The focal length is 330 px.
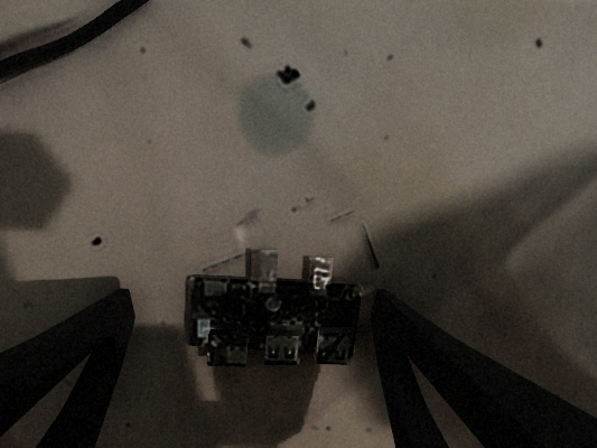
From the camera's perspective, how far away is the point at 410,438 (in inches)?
3.52

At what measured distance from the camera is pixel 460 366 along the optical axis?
0.069 metres

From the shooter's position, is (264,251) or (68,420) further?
(264,251)

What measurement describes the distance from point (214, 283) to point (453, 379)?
8.0cm

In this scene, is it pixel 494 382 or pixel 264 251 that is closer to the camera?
pixel 494 382

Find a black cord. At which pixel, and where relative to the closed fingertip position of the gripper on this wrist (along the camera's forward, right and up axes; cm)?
(20, 62), offset (-1.3, -7.2, 7.8)

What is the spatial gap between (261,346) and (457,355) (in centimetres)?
7.3

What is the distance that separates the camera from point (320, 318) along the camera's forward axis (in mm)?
125

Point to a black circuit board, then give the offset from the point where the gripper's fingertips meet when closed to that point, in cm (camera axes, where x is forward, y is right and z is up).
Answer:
(252,300), offset (0.9, -0.2, -0.1)

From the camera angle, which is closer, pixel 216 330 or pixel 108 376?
pixel 108 376

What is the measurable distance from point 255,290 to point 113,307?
1.84 inches

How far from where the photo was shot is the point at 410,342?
8.8 centimetres

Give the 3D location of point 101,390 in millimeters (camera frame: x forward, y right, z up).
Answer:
(91, -56, -47)

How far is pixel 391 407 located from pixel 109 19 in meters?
0.147

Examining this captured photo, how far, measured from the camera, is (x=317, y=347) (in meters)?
0.123

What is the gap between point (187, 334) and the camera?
12.2 centimetres

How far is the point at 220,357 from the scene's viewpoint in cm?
12.0

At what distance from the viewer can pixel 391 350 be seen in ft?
0.340

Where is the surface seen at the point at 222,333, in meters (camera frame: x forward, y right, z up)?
(0.120, -0.028, -0.040)
